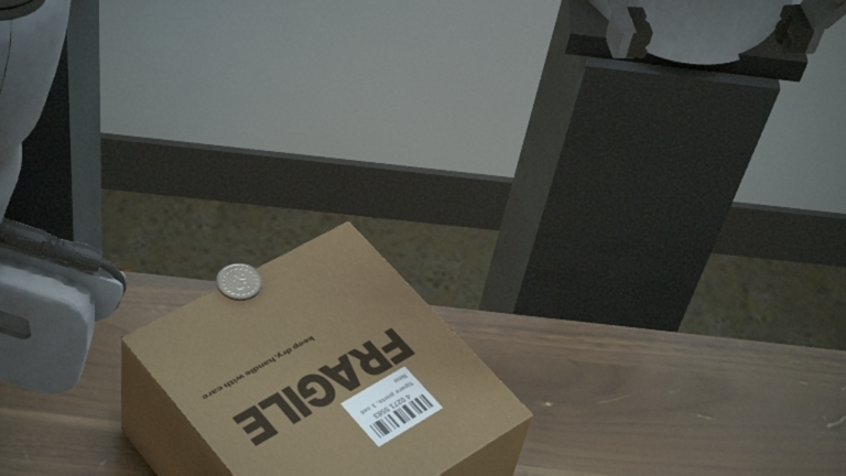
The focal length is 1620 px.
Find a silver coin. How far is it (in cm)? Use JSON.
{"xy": [229, 285], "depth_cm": 85.0}
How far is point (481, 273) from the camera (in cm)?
213.5
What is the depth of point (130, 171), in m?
2.112
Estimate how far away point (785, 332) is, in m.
2.144
